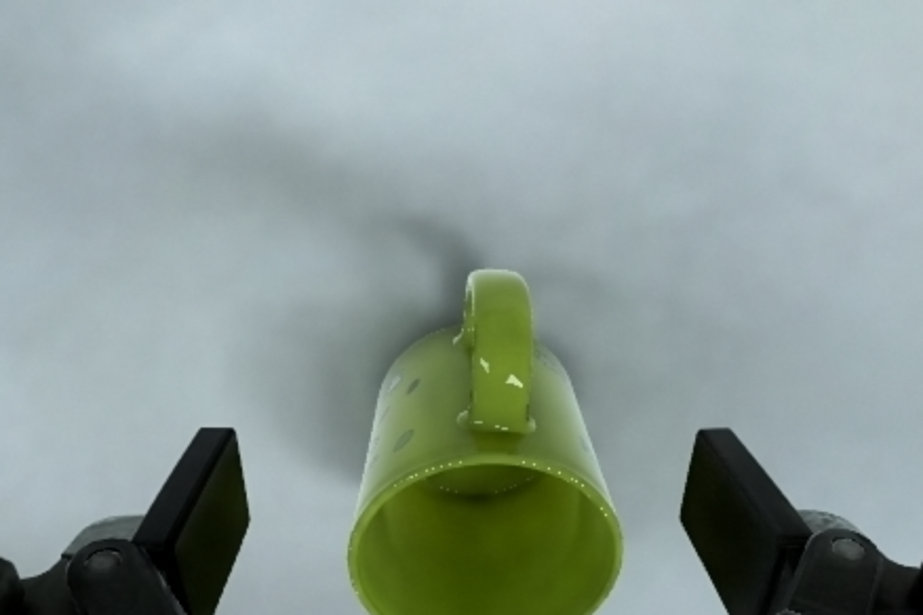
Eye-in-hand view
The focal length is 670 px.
1. State whether the green cup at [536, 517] appears left or right of the gripper. Answer in a sentence.
For alignment with the green cup, the direction of travel is right.
2. What movement along the gripper's own three axes takes its tips to the point at [28, 152]? Answer in a sentence.
Your fingertips get to the point at [28, 152] if you move the hand 17.6 centimetres left, 5.7 centimetres up and 13.2 centimetres forward.
3. Q: Based on the wrist camera image, which vertical direction must the end effector shift to point directly at the green cup? Answer in a sentence.
To point right at the green cup, the image-frame shift for the gripper is down.
